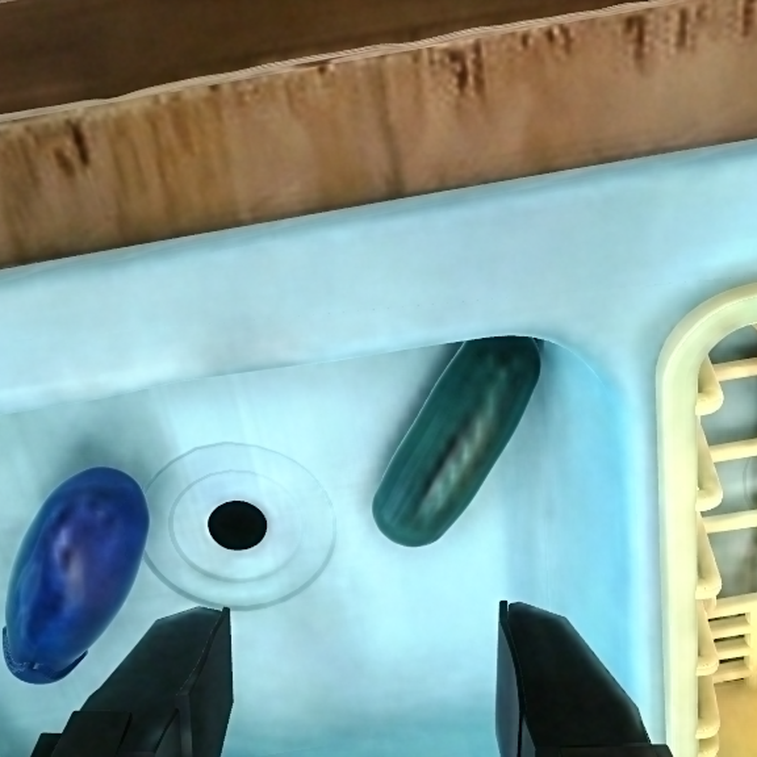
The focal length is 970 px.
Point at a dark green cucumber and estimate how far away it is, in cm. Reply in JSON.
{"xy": [412, 484], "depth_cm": 25.7}
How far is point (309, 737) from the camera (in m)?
0.327
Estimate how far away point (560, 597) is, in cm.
29.6
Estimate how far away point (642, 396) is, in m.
0.212
